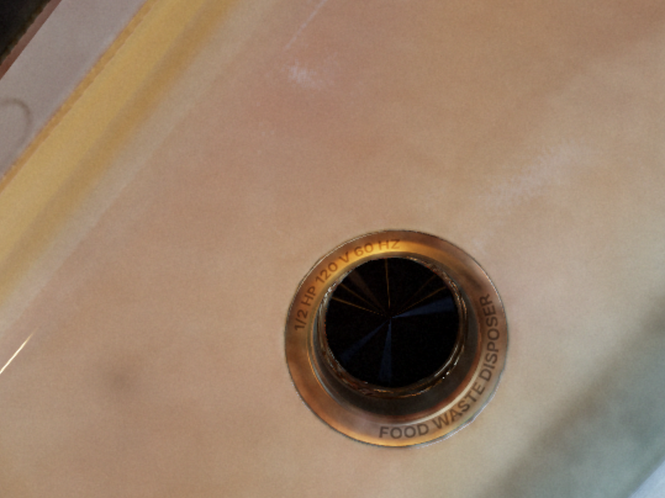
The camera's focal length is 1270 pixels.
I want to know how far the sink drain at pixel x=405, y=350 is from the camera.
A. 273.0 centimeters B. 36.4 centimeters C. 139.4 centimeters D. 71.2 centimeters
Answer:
D. 71.2 centimeters
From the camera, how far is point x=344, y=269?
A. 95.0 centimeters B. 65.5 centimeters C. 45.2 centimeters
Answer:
B. 65.5 centimeters
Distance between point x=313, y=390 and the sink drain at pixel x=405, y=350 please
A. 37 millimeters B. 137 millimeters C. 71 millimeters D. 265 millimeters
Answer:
C. 71 millimeters
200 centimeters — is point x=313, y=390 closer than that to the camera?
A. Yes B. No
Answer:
A. Yes
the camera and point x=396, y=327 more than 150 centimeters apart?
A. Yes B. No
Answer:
B. No
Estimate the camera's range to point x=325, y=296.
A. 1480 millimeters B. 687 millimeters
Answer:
B. 687 millimeters
